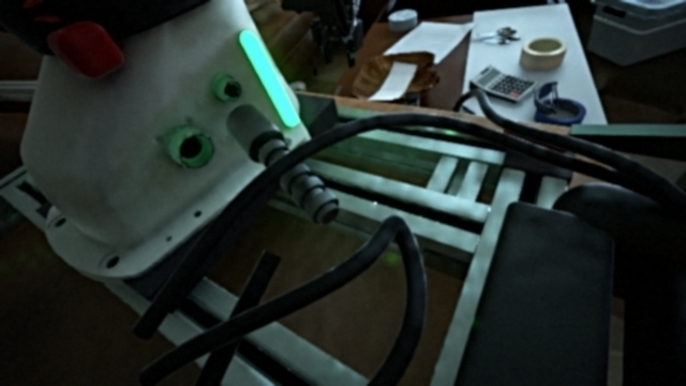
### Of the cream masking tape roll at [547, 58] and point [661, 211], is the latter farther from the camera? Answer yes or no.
No

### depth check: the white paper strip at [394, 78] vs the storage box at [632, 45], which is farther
The storage box

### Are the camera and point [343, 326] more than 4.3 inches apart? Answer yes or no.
Yes

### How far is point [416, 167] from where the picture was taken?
10.0 inches

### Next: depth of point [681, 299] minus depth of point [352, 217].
-3.4 inches

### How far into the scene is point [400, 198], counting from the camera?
8.2 inches

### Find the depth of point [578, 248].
5.6 inches

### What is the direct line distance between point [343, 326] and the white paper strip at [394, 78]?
34.3 inches

